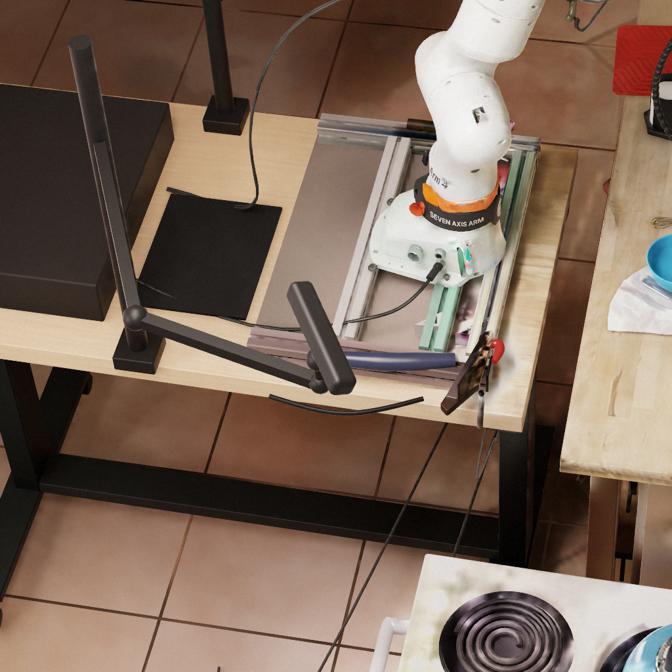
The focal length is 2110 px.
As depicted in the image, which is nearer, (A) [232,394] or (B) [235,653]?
(B) [235,653]

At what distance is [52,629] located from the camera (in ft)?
13.46

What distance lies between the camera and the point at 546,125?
4947 mm

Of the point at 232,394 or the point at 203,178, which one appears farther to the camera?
the point at 232,394

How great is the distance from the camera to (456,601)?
3.02m

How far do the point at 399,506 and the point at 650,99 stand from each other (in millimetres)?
988

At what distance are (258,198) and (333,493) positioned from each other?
2.796 feet

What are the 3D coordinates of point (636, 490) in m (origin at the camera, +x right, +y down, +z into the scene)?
(0.504, 0.260, 3.550)

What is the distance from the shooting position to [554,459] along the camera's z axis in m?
4.31

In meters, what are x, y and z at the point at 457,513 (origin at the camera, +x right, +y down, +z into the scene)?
(0.235, 0.345, 4.108)

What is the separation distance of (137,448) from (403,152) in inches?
42.12

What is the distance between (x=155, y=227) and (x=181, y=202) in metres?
0.07

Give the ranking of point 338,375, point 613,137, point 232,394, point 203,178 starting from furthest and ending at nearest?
point 613,137, point 232,394, point 203,178, point 338,375

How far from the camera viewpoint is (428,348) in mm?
3343

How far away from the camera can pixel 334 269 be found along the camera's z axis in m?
3.52

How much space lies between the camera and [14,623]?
411.7 centimetres

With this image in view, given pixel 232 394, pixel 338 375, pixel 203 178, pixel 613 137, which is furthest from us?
pixel 613 137

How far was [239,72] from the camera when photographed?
5.13m

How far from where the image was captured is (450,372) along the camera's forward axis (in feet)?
10.85

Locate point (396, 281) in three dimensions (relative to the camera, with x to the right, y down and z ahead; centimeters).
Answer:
(9.9, -9.1, 349.3)

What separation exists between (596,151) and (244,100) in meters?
1.35

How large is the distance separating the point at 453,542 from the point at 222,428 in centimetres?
61.1

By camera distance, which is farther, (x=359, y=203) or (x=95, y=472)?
(x=95, y=472)
